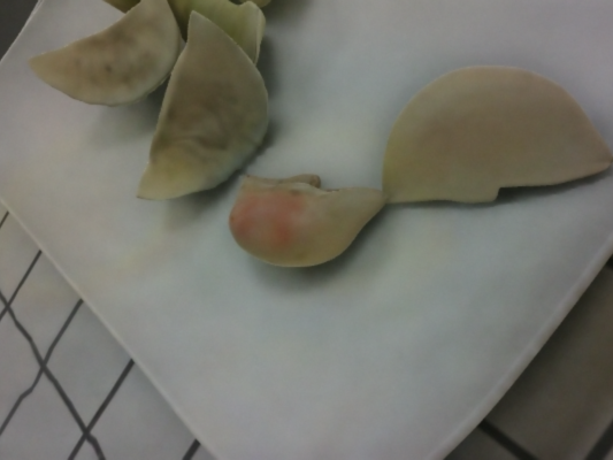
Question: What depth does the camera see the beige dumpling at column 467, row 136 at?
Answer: 7.9 cm

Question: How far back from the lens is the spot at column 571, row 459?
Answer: 7.9 cm

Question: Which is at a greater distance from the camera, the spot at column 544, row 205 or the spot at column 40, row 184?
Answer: the spot at column 40, row 184

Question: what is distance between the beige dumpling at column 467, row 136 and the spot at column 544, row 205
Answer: 2.4 cm

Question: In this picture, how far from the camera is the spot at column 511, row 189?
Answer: 8.9 cm

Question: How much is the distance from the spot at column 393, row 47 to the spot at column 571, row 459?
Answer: 11.2 cm

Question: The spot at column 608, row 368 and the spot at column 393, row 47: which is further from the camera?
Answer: the spot at column 393, row 47

